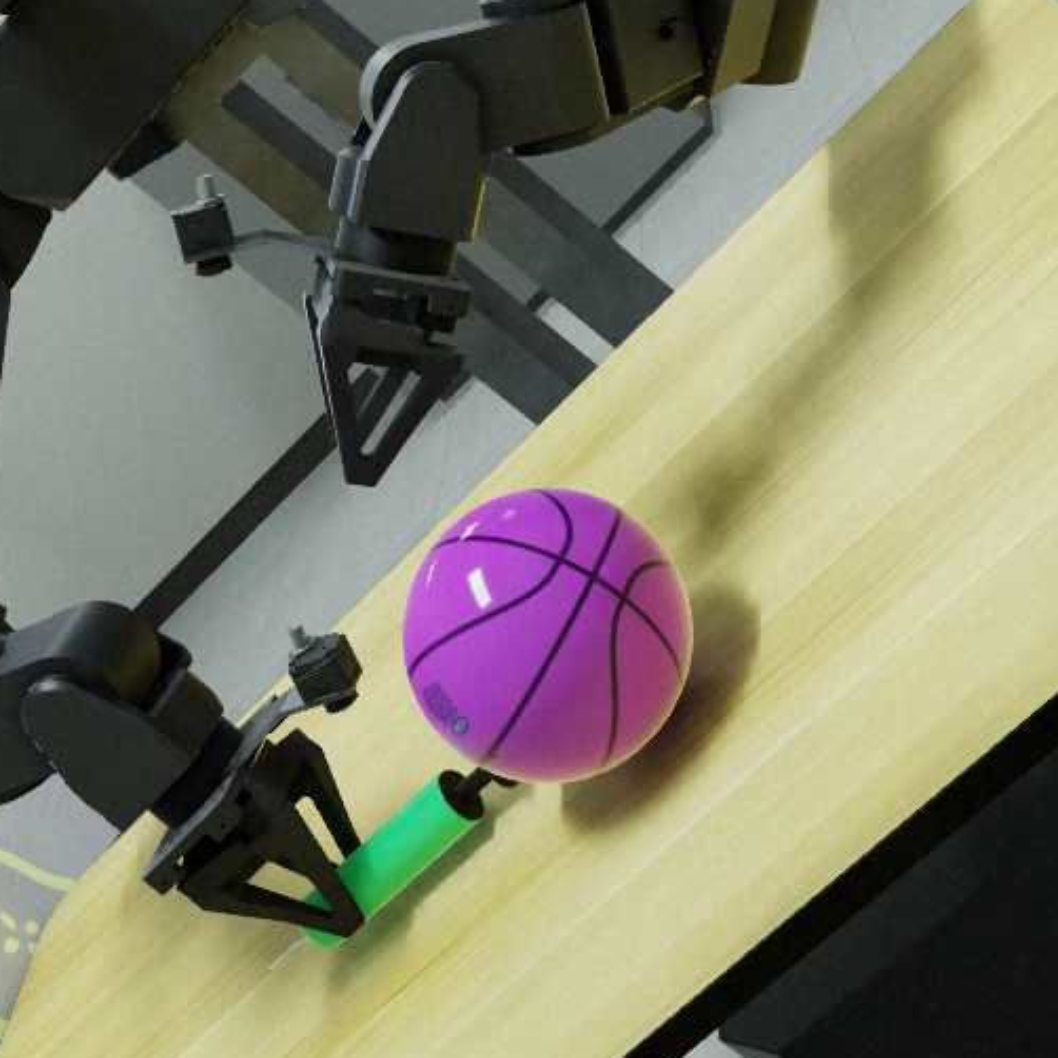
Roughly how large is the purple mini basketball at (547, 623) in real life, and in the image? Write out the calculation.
Real size ≈ 12.8 cm
Opposite edges: (547, 488), (547, 783)
Size in pixels = 783 - 488 = 295 px
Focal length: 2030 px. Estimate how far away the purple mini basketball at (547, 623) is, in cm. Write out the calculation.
Distance from the camera = focal length × real size / size in pixels = 2030 × 12.8 / 295 = 88.1 cm
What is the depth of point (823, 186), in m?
1.23
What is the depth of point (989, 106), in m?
1.11
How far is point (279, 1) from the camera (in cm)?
147.5
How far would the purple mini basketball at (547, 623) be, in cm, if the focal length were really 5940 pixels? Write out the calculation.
Distance from the camera = focal length × real size / size in pixels = 5940 × 12.8 / 295 = 257.7 cm
